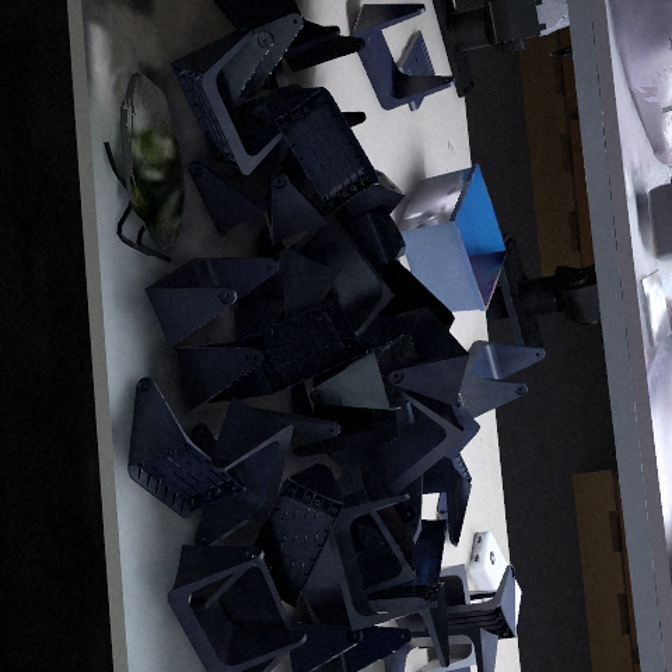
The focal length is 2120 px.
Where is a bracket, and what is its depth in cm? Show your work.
Pixel: (303, 499)
Edges: (267, 516), (326, 544)
Apparent span = sqrt((326 - 267)^2 + (544 - 516)^2) = 65 px
Real span: about 7.3 cm
Distance from the camera = focal length * real span / apparent span = 2120 * 7.3 / 65 = 238.1 cm
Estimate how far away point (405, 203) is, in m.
3.068
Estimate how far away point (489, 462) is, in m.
3.251
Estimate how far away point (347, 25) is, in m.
2.955
